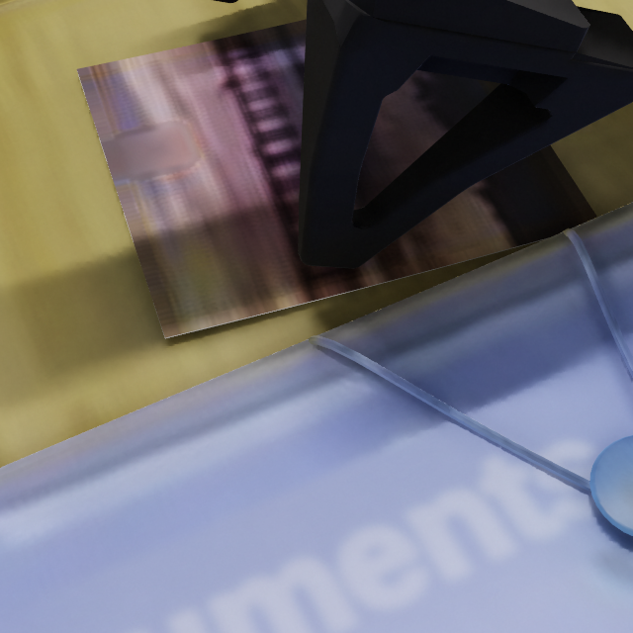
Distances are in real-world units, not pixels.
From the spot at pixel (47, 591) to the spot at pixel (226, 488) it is 3.8 centimeters.
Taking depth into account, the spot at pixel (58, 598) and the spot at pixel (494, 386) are 9.4 centimeters apart.
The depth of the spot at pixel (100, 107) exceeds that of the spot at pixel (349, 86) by 11.0 centimeters.
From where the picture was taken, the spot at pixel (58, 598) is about 24.1 centimeters away.
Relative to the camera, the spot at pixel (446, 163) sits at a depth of 27.0 centimeters.
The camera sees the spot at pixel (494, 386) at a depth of 26.8 centimeters.
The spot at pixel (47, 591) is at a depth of 24.2 centimeters.
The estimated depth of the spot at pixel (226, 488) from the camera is 25.5 centimeters.
